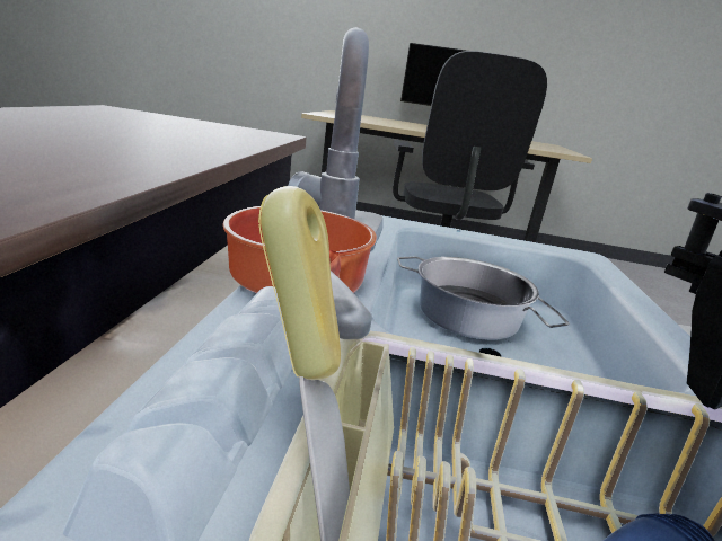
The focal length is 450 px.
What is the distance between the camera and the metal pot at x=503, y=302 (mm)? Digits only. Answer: 399
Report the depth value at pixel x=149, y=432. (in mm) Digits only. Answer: 116
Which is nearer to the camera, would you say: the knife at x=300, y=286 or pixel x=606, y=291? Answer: knife at x=300, y=286
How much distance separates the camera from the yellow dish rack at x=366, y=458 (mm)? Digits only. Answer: 143
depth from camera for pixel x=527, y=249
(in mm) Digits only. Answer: 410
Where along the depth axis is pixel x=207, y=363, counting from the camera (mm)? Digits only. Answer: 146
